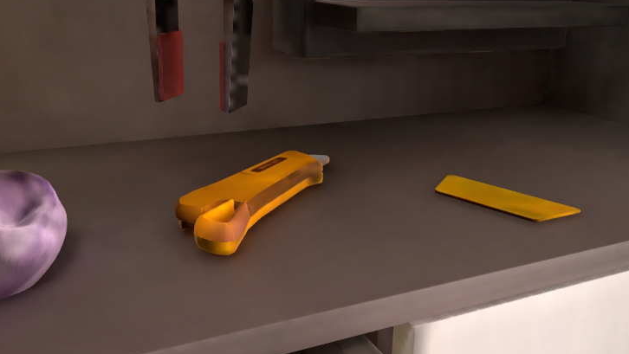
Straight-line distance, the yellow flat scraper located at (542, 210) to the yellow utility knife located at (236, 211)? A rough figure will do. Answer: about 20 cm
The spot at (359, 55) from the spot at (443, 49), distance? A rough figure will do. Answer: about 9 cm
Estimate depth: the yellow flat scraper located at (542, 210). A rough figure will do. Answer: about 41 cm
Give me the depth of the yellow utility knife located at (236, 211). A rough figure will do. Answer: about 35 cm
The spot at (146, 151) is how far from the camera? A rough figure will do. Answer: about 53 cm
